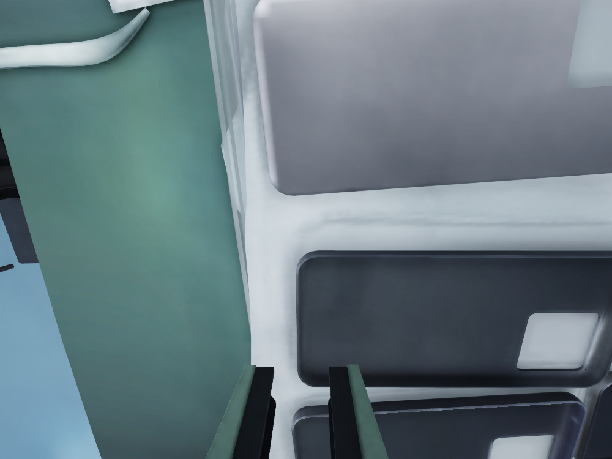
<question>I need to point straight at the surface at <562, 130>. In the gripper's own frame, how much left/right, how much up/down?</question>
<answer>11.1 cm to the right / 10.4 cm up</answer>
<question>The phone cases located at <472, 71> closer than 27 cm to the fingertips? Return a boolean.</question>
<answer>true</answer>
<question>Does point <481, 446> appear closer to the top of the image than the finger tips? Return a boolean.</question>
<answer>false</answer>
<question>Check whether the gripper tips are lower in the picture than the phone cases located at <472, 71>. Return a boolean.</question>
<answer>true</answer>
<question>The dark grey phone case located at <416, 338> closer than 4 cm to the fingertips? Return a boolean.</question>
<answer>false</answer>
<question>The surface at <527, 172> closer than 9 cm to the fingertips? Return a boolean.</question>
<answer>false</answer>
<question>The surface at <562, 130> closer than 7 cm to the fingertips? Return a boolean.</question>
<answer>false</answer>
